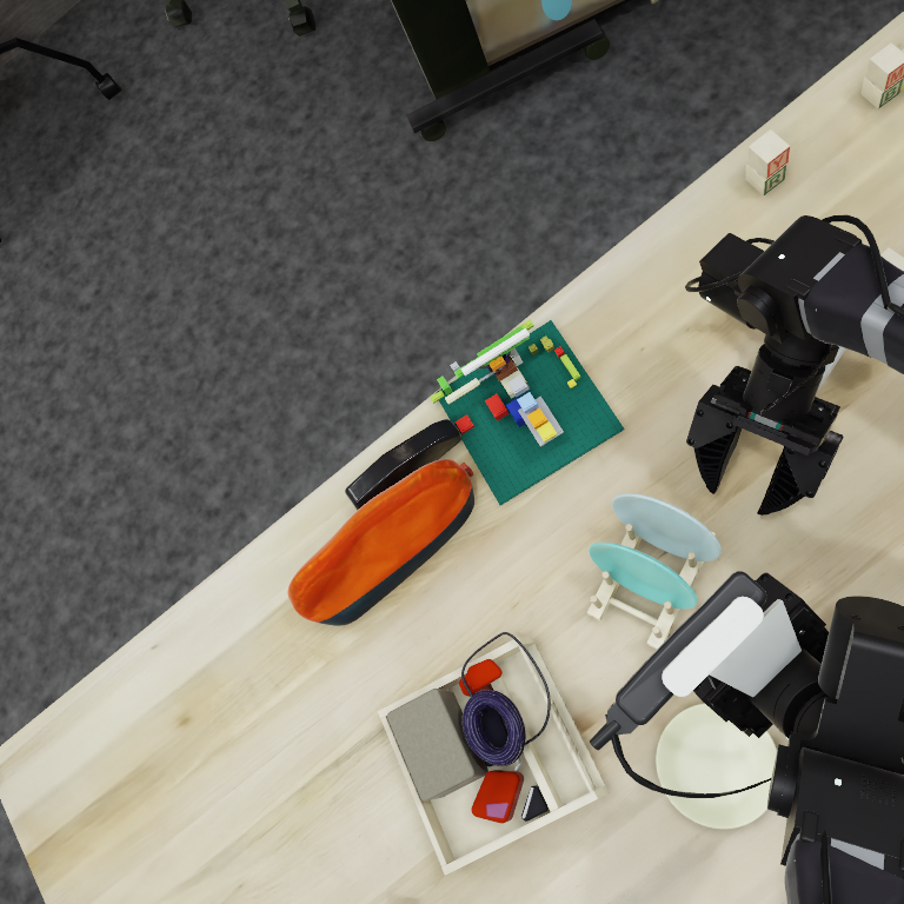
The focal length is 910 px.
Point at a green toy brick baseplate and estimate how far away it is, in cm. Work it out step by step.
Pixel: (510, 399)
Opposite edges: (484, 348), (562, 467)
Span in pixels = √((562 − 484)² + (467 − 348)²) = 142 px
Physical span ≈ 15.8 cm
Distance = focal length × physical span ÷ span in pixels = 910 × 15.8 ÷ 142 = 101.3 cm
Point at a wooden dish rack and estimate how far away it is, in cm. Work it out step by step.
Pixel: (606, 595)
Opposite edges: (597, 592), (670, 629)
Span in pixels = √((670 − 597)² + (629 − 592)²) = 82 px
Physical span ≈ 8.2 cm
Distance = focal length × physical span ÷ span in pixels = 910 × 8.2 ÷ 82 = 91.0 cm
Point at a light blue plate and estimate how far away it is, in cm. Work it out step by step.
Pixel: (667, 534)
Opposite edges: (613, 500), (720, 553)
Span in pixels = √((720 − 613)² + (553 − 500)²) = 119 px
Physical span ≈ 11.3 cm
Distance = focal length × physical span ÷ span in pixels = 910 × 11.3 ÷ 119 = 86.4 cm
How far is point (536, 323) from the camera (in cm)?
106.9
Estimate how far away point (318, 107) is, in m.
2.350
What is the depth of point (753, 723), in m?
0.715
